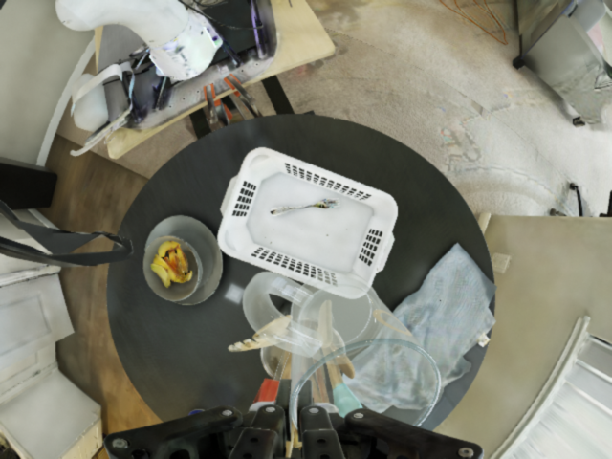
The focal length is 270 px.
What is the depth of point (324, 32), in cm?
55.6
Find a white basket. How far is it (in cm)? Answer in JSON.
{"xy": [311, 233], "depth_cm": 55.7}
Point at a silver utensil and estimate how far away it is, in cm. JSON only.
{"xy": [284, 209], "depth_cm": 54.8}
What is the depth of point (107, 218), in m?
1.321
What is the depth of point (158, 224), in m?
0.535
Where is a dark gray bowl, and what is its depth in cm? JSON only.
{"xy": [155, 280], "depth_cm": 51.4}
